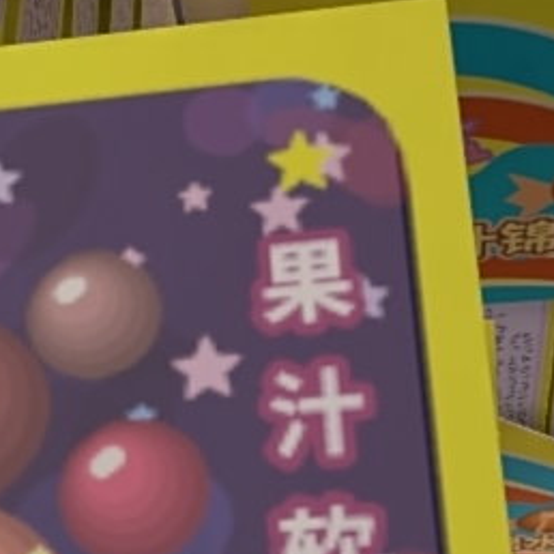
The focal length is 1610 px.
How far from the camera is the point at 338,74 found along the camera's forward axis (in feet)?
0.505

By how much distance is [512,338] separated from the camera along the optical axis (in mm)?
361

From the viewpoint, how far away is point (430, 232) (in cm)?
14.7

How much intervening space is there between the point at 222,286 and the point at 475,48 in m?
0.137

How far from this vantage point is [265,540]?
13.8cm

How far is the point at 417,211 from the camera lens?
0.148 m

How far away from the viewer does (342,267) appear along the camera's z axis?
0.481ft

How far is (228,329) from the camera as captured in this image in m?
0.145

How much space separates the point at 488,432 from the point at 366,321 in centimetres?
1.5

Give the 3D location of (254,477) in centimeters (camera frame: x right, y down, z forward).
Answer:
(-0.2, 1.7, 14.0)

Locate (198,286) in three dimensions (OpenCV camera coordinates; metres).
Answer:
(-0.007, 0.001, 0.147)

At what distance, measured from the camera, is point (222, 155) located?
0.498ft

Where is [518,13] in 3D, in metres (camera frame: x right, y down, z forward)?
(0.039, -0.042, 0.266)

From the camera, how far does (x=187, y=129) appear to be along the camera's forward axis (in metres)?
0.153
